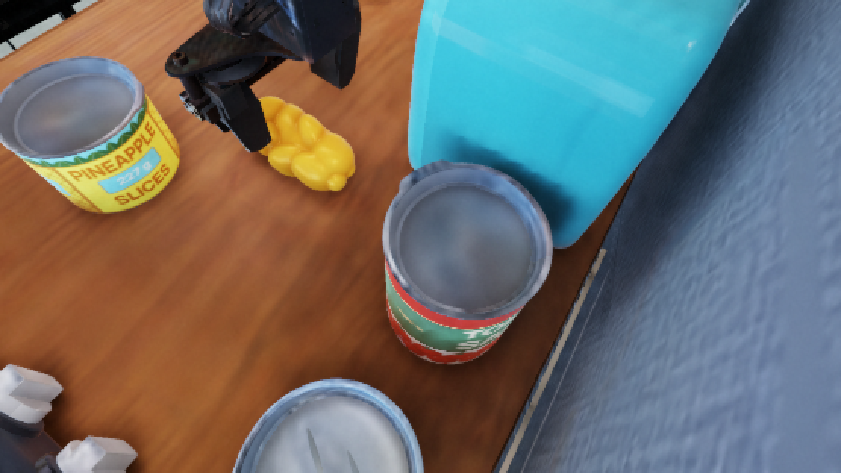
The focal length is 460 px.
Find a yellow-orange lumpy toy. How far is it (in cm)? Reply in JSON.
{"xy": [302, 150], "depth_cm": 27.0}
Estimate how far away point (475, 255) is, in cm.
18.3
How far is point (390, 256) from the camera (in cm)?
17.2
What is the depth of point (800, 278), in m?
0.09
